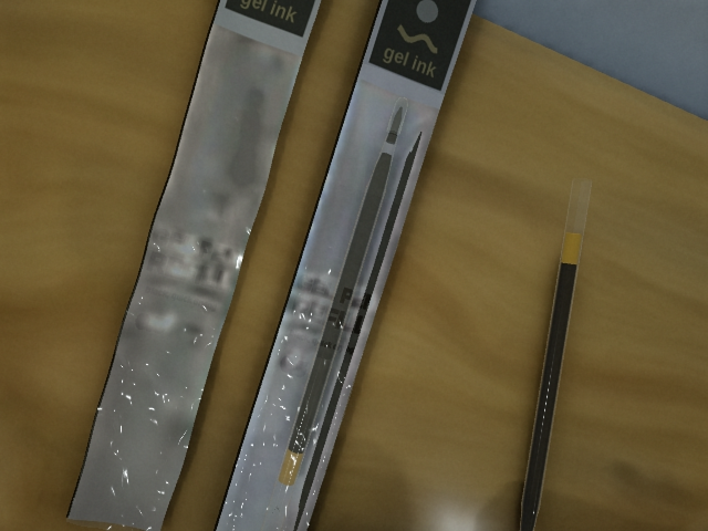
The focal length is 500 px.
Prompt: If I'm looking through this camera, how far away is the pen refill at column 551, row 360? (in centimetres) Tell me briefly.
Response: Approximately 15.7 centimeters.

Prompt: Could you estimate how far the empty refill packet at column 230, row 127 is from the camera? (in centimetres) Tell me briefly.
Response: I'd estimate 13.6 centimeters.

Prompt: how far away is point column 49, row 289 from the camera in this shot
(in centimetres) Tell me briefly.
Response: The depth is 13.5 centimeters.

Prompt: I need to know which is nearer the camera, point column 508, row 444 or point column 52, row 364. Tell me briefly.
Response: Point column 52, row 364 is closer.

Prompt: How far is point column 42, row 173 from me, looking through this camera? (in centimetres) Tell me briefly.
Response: Point column 42, row 173 sits about 13.3 centimeters away.

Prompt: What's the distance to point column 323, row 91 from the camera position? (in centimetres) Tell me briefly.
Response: Somewhere near 14.4 centimeters.

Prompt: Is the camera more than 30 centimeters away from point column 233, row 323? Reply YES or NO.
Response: NO

